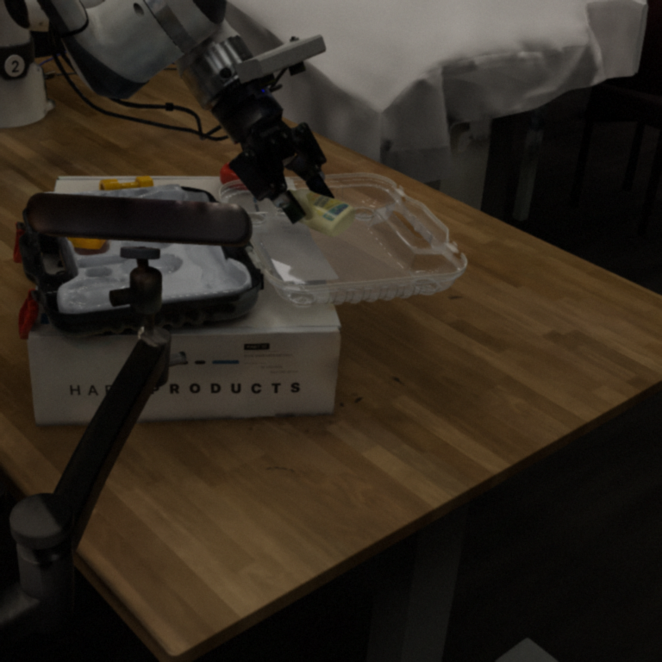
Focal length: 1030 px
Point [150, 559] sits 95.0cm from the camera.
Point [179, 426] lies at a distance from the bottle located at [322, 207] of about 32.2cm.
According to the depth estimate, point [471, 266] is 150.1cm from the camera.
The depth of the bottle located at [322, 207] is 124.9cm.
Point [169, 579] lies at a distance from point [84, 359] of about 26.5cm.
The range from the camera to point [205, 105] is 123.5cm.
